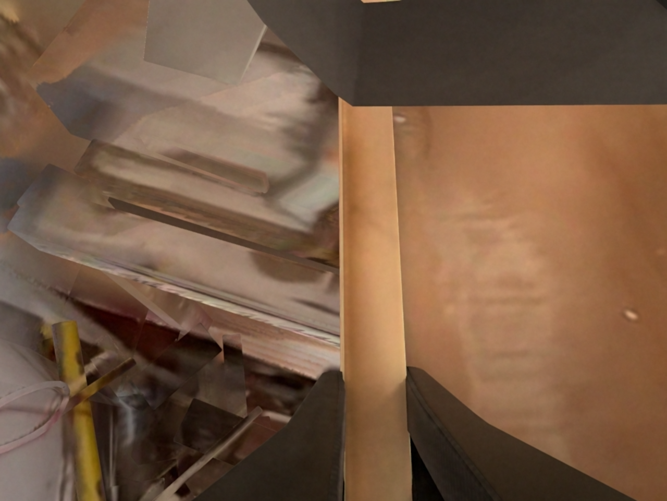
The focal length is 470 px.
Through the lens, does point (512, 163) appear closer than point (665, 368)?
No

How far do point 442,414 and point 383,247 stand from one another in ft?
0.140

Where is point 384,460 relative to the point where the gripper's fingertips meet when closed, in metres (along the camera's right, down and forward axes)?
(0.001, 0.009, -0.017)

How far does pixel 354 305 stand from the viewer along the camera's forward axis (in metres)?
0.105

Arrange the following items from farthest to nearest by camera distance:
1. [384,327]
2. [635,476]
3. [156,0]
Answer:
[156,0] > [635,476] > [384,327]

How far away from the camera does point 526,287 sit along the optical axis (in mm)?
147

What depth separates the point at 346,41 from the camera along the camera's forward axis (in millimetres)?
19

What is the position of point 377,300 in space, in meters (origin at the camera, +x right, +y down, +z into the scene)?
(0.010, 0.011, 0.106)

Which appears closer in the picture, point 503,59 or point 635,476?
point 503,59

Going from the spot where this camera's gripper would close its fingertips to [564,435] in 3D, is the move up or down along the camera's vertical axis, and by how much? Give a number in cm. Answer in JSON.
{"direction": "down", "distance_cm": 1.9}

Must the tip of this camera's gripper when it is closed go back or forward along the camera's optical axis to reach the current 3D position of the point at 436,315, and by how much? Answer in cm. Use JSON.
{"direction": "forward", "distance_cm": 3.3}

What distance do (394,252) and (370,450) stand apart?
1.68 inches

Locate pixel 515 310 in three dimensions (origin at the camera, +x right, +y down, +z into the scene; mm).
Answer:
(56, 18, 145)

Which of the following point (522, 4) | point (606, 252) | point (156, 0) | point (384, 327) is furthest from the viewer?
point (156, 0)

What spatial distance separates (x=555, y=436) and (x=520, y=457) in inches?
3.28

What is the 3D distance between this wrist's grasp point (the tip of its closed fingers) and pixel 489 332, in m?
0.050

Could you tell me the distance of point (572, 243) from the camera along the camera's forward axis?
0.501 feet

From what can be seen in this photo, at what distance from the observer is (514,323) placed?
0.143 metres

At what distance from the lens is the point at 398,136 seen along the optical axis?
0.548 ft

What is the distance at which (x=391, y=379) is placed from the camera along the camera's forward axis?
10.0 centimetres

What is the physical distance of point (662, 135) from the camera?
167 millimetres

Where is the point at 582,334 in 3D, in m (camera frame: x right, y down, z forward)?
(0.075, 0.025, 0.142)

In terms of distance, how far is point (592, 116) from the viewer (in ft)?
0.558

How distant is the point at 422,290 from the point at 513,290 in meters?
0.028

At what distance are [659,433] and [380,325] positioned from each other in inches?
3.64

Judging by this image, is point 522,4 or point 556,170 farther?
point 556,170

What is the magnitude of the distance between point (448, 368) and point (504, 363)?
0.64 inches
